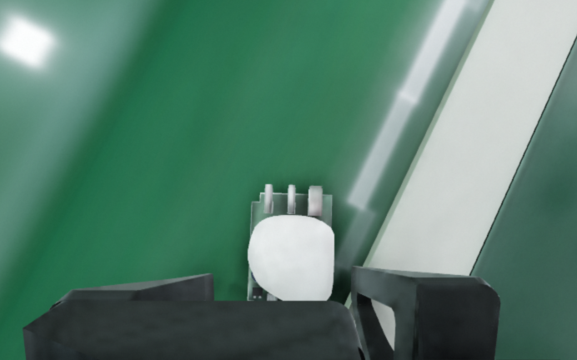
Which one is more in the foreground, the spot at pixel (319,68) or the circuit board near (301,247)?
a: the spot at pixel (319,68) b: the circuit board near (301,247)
b

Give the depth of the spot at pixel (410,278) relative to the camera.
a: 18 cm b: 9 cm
b

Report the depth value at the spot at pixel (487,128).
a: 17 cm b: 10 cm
a

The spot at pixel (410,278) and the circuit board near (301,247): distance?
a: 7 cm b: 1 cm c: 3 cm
a

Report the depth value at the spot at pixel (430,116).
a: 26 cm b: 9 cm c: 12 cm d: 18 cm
d

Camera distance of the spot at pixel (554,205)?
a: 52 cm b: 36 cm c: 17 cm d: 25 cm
c

